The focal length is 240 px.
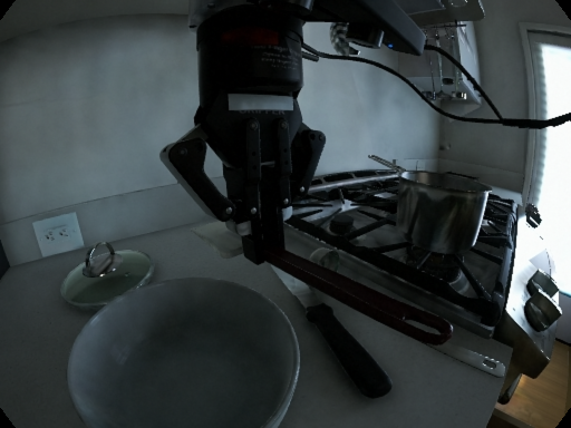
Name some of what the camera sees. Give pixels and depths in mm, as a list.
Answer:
- scraper (322, 278): 145 mm
- silver saucepan (452, 212): 272 mm
- steel ladle (462, 357): 165 mm
- glass pot lid (115, 269): 289 mm
- offset spreader (331, 330): 215 mm

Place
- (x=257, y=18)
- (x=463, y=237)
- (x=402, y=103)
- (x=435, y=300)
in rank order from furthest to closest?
(x=402, y=103)
(x=463, y=237)
(x=435, y=300)
(x=257, y=18)

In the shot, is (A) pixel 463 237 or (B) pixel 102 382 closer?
(B) pixel 102 382

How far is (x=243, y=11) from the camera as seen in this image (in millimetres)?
101

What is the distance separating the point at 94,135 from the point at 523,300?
80.9cm

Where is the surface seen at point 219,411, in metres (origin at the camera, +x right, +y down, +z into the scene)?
(-0.052, 0.156, 0.137)

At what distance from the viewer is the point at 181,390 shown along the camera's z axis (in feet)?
0.494

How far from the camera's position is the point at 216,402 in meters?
0.145

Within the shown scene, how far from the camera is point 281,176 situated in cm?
16.7

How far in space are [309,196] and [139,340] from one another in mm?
527

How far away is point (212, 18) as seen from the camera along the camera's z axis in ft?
0.346

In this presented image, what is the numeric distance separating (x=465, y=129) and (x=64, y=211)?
1945 millimetres

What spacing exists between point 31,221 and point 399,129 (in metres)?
1.386

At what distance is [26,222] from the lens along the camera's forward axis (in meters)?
0.295

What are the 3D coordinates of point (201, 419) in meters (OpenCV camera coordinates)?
(-0.065, 0.160, 0.127)

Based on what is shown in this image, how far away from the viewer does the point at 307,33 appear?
60.0 centimetres

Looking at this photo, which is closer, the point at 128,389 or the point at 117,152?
the point at 128,389

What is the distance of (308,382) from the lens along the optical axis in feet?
0.565
